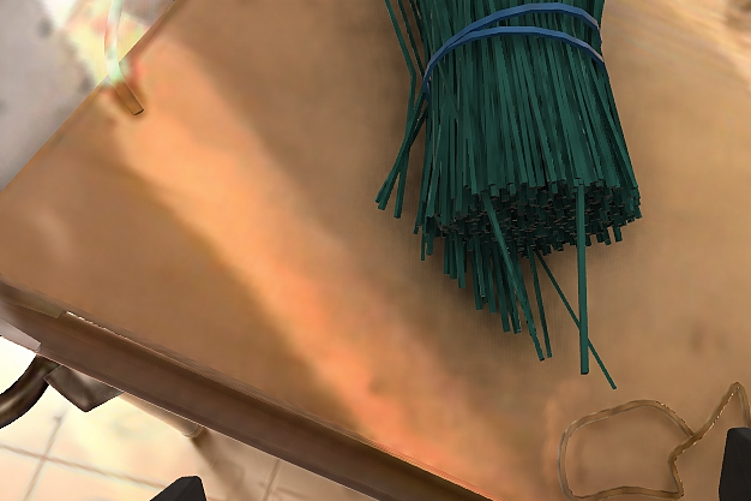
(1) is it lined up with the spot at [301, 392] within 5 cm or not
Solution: Yes.
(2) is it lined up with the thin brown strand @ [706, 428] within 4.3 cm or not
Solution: No.
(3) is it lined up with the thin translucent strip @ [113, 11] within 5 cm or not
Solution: No.
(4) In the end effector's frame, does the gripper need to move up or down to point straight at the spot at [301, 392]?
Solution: down
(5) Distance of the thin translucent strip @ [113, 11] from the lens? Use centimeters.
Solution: 17.7
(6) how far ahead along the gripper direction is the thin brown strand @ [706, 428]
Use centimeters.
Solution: 3.8
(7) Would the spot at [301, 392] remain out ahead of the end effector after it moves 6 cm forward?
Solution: No.
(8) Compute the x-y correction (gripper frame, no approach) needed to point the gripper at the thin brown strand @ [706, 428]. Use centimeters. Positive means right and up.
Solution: 5.5, -2.3
